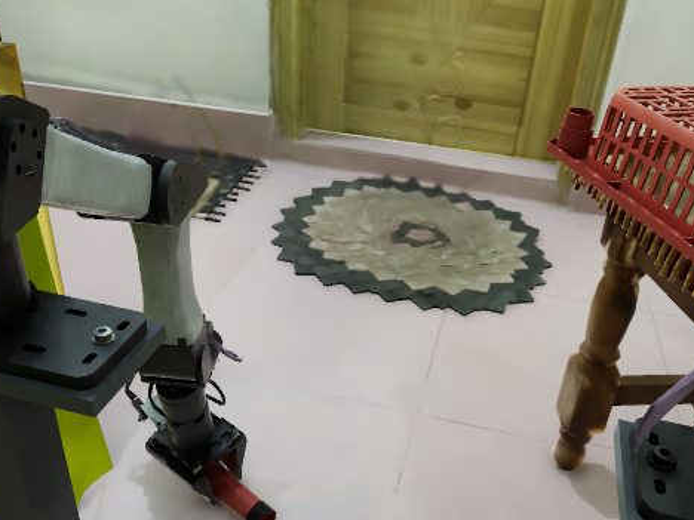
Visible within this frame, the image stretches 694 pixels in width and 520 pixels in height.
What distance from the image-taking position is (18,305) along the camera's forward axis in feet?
1.399

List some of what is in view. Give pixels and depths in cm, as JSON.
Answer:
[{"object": "red leg", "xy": [240, 504], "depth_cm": 93.2}]

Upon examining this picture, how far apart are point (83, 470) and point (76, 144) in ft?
2.036

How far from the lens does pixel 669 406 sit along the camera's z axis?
0.974 feet

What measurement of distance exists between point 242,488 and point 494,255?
0.899 m

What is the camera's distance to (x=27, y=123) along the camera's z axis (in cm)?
40.0

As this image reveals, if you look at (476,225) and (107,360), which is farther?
(476,225)

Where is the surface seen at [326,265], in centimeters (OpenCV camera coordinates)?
(-4.4, 1.4, 154.3)

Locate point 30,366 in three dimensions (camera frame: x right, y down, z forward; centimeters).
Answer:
(-17.9, 6.1, 39.5)

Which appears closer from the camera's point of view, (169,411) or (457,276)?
(169,411)

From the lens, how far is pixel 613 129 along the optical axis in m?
0.669

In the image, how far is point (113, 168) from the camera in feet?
1.856

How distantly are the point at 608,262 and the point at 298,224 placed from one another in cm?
96.7

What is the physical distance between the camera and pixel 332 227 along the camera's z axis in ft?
5.609

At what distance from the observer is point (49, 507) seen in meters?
0.513

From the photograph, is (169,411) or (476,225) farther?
(476,225)

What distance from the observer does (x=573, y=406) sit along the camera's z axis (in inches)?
38.00

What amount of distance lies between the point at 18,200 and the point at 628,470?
369 millimetres
